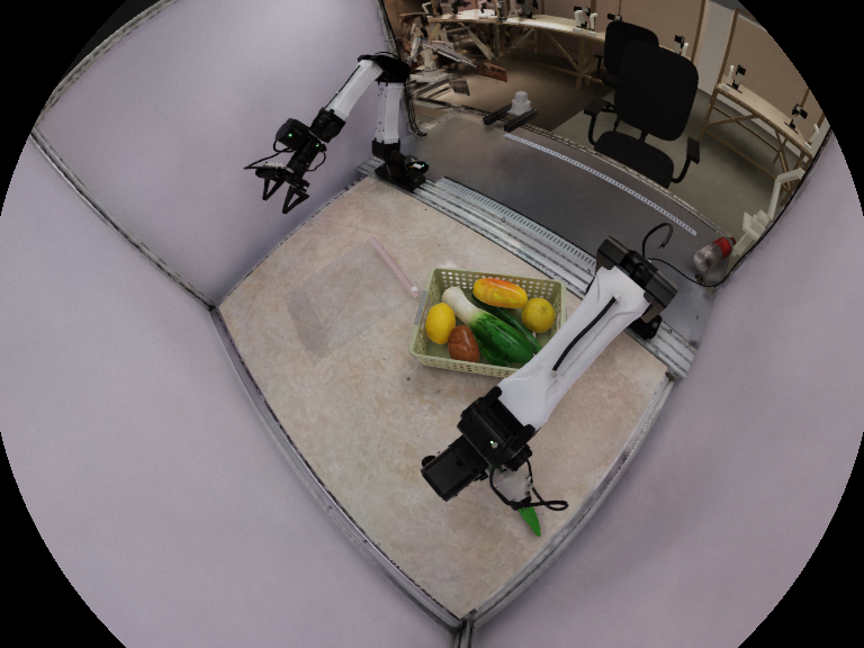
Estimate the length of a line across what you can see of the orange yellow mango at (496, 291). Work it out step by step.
Real span ≈ 11.8 cm
Edges: (472, 287), (527, 298)
Span in the image = sqrt((527 - 472)^2 + (298 - 287)^2) = 56 px
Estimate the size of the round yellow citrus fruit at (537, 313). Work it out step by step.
Real span ≈ 7.1 cm
Edges: (537, 298), (537, 332)
Span in the image = 332 - 298 = 34 px
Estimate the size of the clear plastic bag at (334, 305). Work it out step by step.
Real span ≈ 31.0 cm
Edges: (296, 331), (396, 264)
Span in the image = sqrt((396 - 296)^2 + (331 - 264)^2) = 120 px
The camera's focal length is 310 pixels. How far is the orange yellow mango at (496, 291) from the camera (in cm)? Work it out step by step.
Depth = focal length * real span / span in the image = 310 * 11.8 / 56 = 65.3 cm
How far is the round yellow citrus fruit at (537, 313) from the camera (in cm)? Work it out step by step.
Depth = focal length * real span / span in the image = 310 * 7.1 / 34 = 64.7 cm
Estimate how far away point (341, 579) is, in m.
0.38
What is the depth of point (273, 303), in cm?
81.2
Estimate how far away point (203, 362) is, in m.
0.60
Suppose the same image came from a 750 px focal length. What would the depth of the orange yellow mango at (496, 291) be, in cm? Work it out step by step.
Depth = focal length * real span / span in the image = 750 * 11.8 / 56 = 158.0 cm
